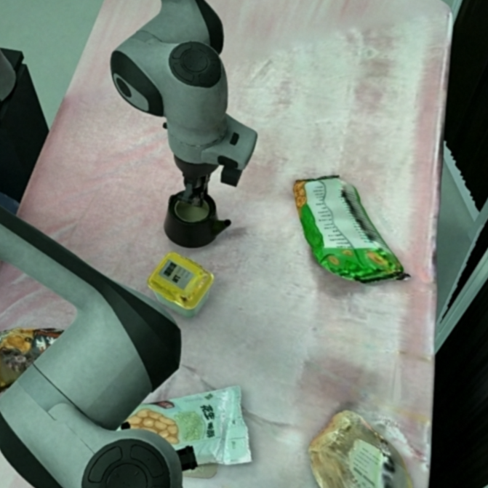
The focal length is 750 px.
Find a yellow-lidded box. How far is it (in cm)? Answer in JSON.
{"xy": [184, 274], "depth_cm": 118.0}
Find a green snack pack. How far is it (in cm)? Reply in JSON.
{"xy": [356, 258], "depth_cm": 126.5}
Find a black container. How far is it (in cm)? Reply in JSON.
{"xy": [183, 232], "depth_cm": 124.0}
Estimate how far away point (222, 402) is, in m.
1.132
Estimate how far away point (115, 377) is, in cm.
64.1
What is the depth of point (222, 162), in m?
1.103
